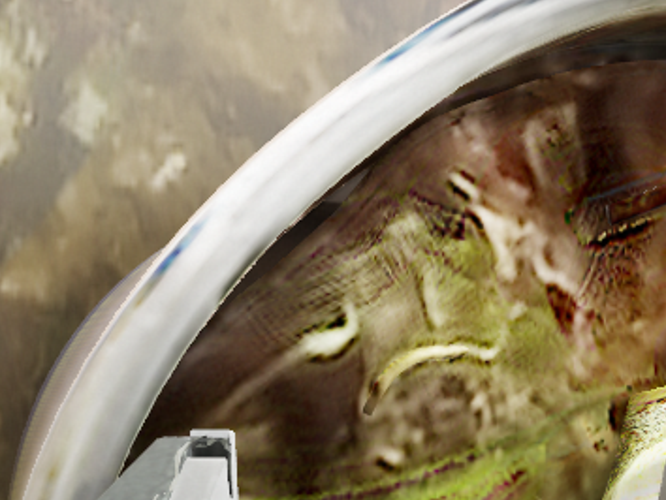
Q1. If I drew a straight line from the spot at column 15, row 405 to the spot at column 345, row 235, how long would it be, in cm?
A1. 10.0

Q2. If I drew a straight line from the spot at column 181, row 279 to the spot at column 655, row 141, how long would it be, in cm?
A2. 5.7

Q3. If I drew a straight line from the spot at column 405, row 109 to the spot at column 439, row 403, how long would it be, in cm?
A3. 3.0

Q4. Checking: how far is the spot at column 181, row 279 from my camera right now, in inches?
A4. 4.4

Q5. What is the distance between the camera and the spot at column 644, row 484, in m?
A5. 0.118

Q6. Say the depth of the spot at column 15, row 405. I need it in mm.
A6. 214

